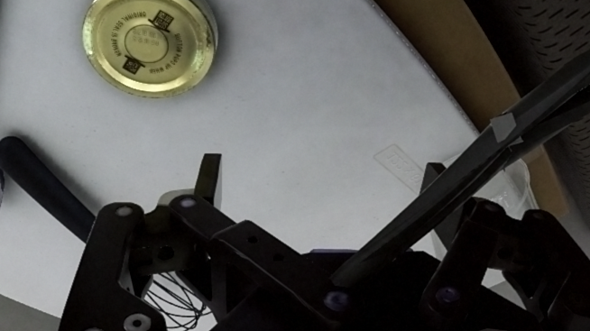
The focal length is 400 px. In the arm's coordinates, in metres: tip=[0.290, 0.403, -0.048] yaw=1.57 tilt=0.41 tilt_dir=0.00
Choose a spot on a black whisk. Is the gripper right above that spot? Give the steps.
Black whisk: pixel (46, 183)
Where the gripper would land: (312, 91)
Offset right in the image: about -0.170 m
Offset up in the image: about -0.068 m
Image right, in the arm's axes = (cos(yaw), sin(yaw)) = (cos(1.57), sin(1.57)) = (0.001, 1.000)
Image up, in the arm's axes = (-sin(yaw), cos(yaw)) = (-1.000, 0.001)
Move = offset right * image right + offset up * image up = -0.170 * (0.001, 1.000) + (-0.068) * (-1.000, 0.001) = (0.068, -0.170) m
Goal = tip + move = (0.290, 0.403) + (0.068, -0.170) = (0.358, 0.233) m
Distance to move = sqrt(0.068^2 + (-0.170)^2) = 0.183 m
Lined up (within 0.02 m)? 0.183 >= 0.02, so no
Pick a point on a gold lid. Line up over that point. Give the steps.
Gold lid: pixel (160, 39)
Where the gripper would land: (312, 91)
Offset right in the image: about -0.076 m
Offset up in the image: about 0.037 m
Image right, in the arm's axes = (cos(yaw), sin(yaw)) = (cos(1.57), sin(1.57)) = (0.001, 1.000)
Image up, in the arm's axes = (-sin(yaw), cos(yaw)) = (-1.000, 0.001)
Move = offset right * image right + offset up * image up = -0.076 * (0.001, 1.000) + 0.037 * (-1.000, 0.001) = (-0.037, -0.076) m
Goal = tip + move = (0.290, 0.403) + (-0.037, -0.076) = (0.253, 0.327) m
Distance to move = sqrt((-0.037)^2 + (-0.076)^2) = 0.085 m
Lined up to begin with (within 0.02 m)? 0.085 >= 0.02, so no
